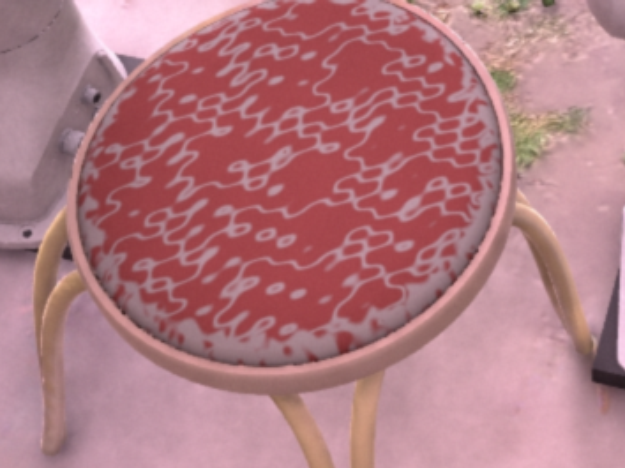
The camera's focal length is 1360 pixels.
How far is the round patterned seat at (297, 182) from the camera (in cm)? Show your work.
True size ≈ 27.4 cm
Edge pixels: (79, 182), (499, 182)
Size in pixels = 499 − 79 = 420 px
Depth = focal length × true size ÷ size in pixels = 1360 × 27.4 ÷ 420 = 88.7 cm
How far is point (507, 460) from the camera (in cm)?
105.1
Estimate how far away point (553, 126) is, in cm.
120.2
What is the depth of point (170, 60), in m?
0.928
